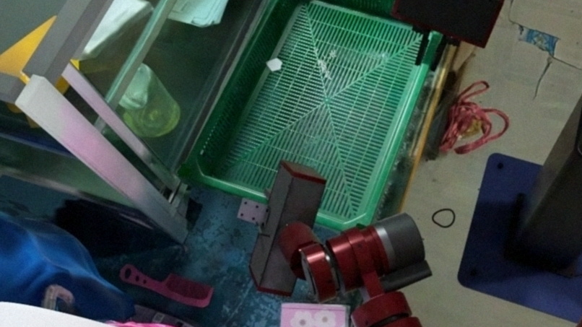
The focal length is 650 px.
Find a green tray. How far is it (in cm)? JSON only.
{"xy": [396, 133], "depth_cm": 95.6}
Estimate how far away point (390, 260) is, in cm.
65.2
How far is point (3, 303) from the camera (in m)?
0.48
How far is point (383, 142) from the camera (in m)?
1.01
